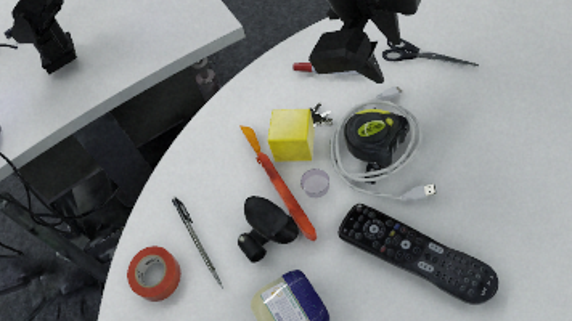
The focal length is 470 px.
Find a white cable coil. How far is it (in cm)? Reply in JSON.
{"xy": [424, 191], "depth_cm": 54.8}
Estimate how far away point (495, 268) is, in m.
0.515
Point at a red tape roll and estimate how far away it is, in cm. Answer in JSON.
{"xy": [138, 267], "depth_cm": 53.0}
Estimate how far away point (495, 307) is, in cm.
49.2
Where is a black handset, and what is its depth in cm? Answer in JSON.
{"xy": [376, 231], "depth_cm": 52.4}
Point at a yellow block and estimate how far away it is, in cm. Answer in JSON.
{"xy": [293, 134], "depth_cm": 57.1}
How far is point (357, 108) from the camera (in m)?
0.614
